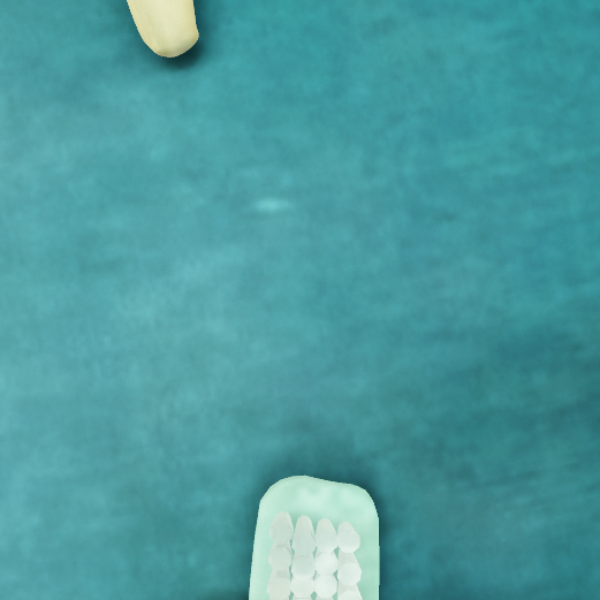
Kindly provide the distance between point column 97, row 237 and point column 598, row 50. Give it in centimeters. 12.9
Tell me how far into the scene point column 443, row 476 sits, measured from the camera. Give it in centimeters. 15.8
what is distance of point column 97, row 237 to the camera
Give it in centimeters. 16.3
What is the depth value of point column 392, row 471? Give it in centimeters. 15.8
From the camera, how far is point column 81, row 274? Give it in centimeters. 16.2
